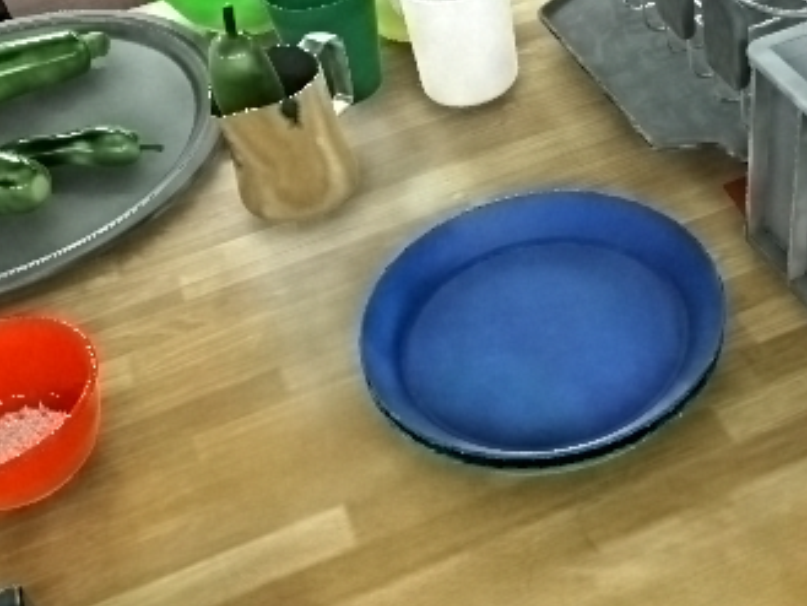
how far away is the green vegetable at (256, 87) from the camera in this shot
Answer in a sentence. In camera coordinates, the green vegetable at (256, 87) has a depth of 67.6 cm.
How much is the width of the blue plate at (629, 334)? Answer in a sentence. The blue plate at (629, 334) is approximately 18.8 cm in width.
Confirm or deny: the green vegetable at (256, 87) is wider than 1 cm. yes
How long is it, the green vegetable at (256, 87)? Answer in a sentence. The true length of the green vegetable at (256, 87), not its pixel size, is 5.4 cm.
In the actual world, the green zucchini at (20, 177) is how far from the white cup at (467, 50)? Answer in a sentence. From the green zucchini at (20, 177) to the white cup at (467, 50) it is 28.8 cm.
